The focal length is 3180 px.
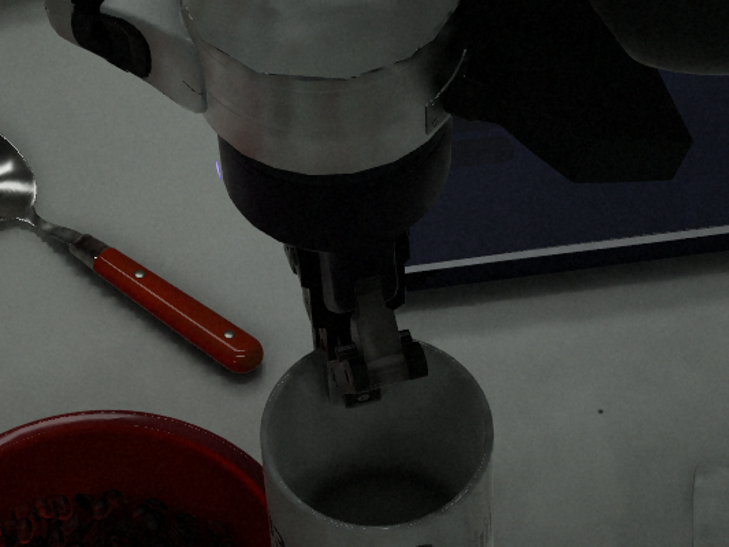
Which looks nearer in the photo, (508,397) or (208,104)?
(208,104)

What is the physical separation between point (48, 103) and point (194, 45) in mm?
463

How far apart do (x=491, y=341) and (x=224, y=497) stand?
0.512 feet

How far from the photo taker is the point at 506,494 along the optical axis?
1285 mm

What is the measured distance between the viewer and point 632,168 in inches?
38.94

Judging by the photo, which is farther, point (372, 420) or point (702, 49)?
point (372, 420)

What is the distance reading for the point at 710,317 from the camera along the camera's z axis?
1338 mm

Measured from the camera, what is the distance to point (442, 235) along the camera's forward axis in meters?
1.34

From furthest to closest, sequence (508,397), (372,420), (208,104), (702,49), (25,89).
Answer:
1. (25,89)
2. (508,397)
3. (372,420)
4. (208,104)
5. (702,49)

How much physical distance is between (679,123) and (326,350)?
172mm

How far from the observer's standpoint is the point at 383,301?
40.85 inches

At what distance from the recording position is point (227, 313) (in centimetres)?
134.3

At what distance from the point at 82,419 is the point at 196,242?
0.490 ft

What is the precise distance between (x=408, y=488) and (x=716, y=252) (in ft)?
0.76

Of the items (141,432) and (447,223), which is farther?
(447,223)

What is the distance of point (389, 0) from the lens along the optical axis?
923 mm

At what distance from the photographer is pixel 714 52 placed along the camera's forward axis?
0.89 metres

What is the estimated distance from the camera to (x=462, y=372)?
1.11 m

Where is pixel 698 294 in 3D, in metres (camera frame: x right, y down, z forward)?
(0.141, 0.009, 1.346)

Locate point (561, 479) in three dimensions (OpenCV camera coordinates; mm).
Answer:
(80, 83, 1290)

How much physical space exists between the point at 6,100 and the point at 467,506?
40.9cm

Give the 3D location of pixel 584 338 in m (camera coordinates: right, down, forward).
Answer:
(0.092, 0.027, 1.332)

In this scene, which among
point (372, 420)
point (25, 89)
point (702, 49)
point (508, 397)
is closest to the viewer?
point (702, 49)
